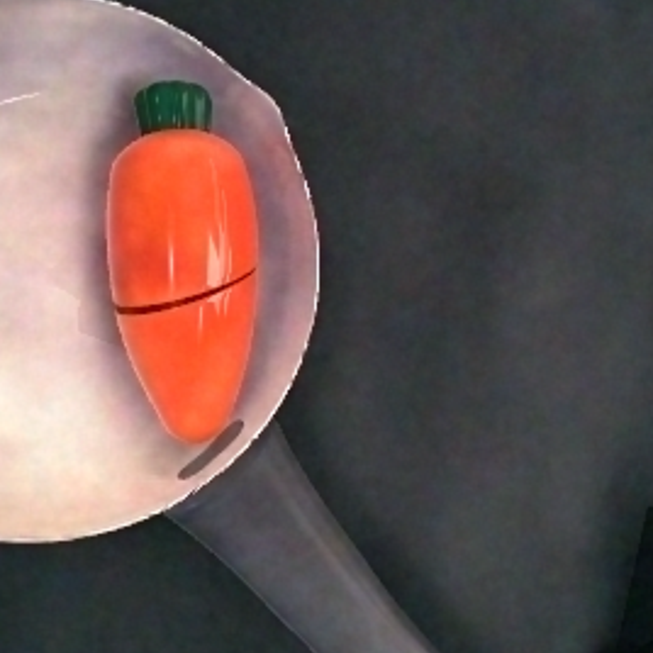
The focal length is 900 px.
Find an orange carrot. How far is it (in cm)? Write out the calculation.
Location: (171, 171)
Edge pixels: (107, 193), (253, 193)
Size in pixels = 253 − 107 = 146 px
Real size ≈ 3.3 cm
Depth = focal length × real size / size in pixels = 900 × 3.3 / 146 = 20.3 cm
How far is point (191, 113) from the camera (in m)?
0.207
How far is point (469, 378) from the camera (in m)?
0.255
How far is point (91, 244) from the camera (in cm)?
21.9
